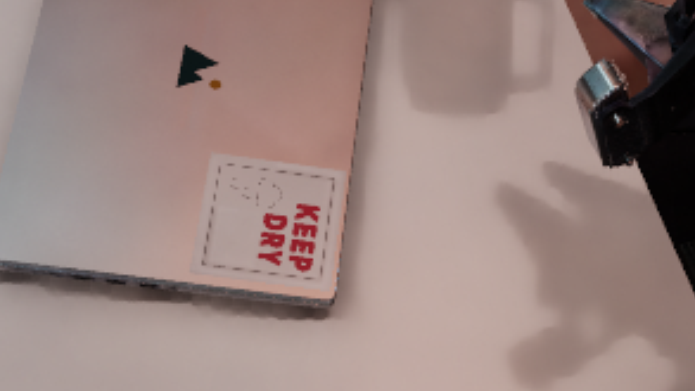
range the silver laptop located at (240, 169) to the point at (141, 105) - 82 millimeters
the point at (228, 278) depth value - 1020 millimeters
sensor-to-silver laptop located at (240, 169) distance - 1058 millimeters
